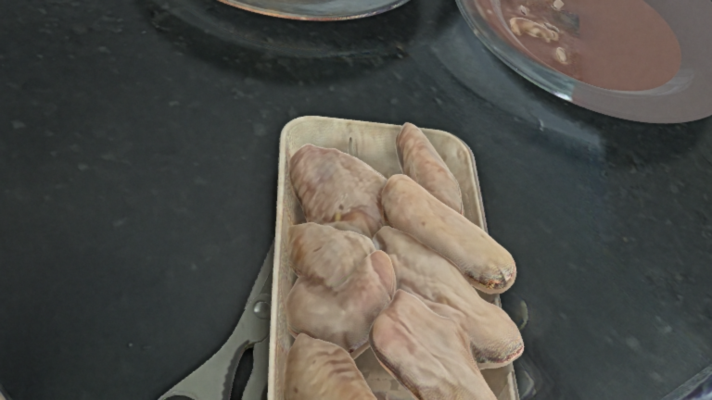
Compute the norm of the vector from the surface at (x=311, y=176) to the raw chicken wings near (x=471, y=335).
1: 12.5 cm
2: 3.2 cm
3: 6.3 cm
4: 1.6 cm
1
The surface at (x=218, y=392) from the surface at (x=253, y=312), distance?
1: 8.9 cm
2: 4.4 cm
2
What's the range from the camera to the surface at (x=253, y=312)?
1: 17.9 cm
2: 138.5 cm
3: 70.0 cm
4: 35.4 cm
4
Depth estimate for the raw chicken wings near (x=471, y=335), please.
1: 63.2 cm
2: 17.1 cm
3: 32.8 cm
3
depth of the surface at (x=667, y=54)
1: 28.3 cm
2: 55.8 cm
2
What's the range from the camera to the surface at (x=419, y=275)?
1: 49.3 cm
2: 24.0 cm
3: 34.4 cm
4: 16.8 cm
3
For the log: distance between the surface at (x=474, y=198) and the surface at (x=667, y=54)?
1: 25.5 cm
2: 14.9 cm
1
how far the surface at (x=419, y=275) from the surface at (x=364, y=146)
1: 6.0 cm
2: 11.6 cm
2
